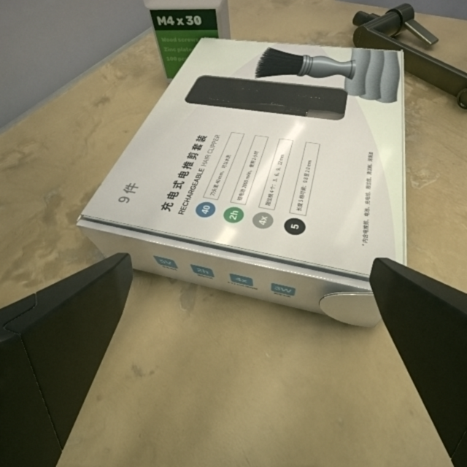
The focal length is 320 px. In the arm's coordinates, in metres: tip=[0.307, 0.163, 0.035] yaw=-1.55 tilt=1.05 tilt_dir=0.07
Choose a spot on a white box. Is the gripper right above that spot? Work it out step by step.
White box: pixel (188, 198)
Going straight down, the gripper lands at: (254, 356)
Gap right in the image ≈ -0.044 m
Gap up in the image ≈ 0.093 m
Image right, in the arm's axes = (cos(yaw), sin(yaw)) = (cos(-1.55), sin(-1.55)) = (0.021, -1.000)
Image up, in the arm's axes = (-sin(yaw), cos(yaw)) = (1.000, 0.021)
Move = gap right · image right + gap up · image up = -0.044 · (0.021, -1.000) + 0.093 · (1.000, 0.021) = (0.092, 0.046) m
New position = tip + move = (0.307, 0.163) + (0.092, 0.046) = (0.399, 0.209) m
Length of the move = √(0.092² + 0.046²) = 0.103 m
Lined up (within 0.02 m)? 0.103 ≥ 0.02, so no
